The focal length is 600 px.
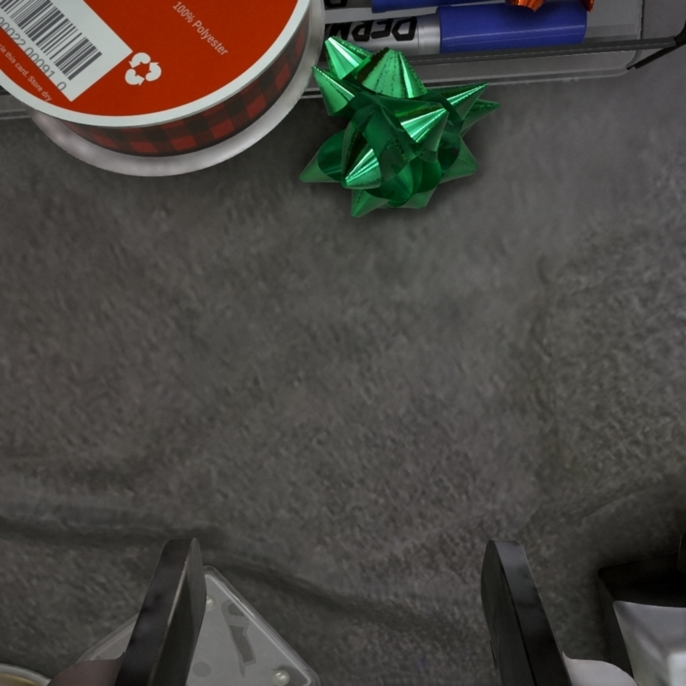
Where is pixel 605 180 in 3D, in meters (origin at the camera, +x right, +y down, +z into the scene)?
(0.100, -0.062, 0.226)

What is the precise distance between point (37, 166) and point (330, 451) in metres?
0.160

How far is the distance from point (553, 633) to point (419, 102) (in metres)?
0.143

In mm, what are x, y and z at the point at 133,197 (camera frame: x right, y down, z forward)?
(-80, -56, 228)

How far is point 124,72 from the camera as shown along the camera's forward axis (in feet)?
0.511

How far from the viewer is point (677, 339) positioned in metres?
0.239

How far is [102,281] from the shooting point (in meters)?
0.236

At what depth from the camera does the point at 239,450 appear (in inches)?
9.94

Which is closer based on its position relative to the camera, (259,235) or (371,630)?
(259,235)

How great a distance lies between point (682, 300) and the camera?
0.235 meters

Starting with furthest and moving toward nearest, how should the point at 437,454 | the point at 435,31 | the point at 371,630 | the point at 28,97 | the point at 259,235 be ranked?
the point at 371,630
the point at 437,454
the point at 259,235
the point at 435,31
the point at 28,97

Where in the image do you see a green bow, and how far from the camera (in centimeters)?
(388, 128), 20.4 centimeters

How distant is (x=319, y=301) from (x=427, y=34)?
3.97 inches

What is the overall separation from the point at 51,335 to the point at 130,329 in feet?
0.107

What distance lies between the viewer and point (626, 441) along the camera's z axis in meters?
0.250

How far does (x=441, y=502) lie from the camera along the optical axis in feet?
0.842

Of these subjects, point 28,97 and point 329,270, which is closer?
point 28,97

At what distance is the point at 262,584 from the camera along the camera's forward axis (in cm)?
26.7
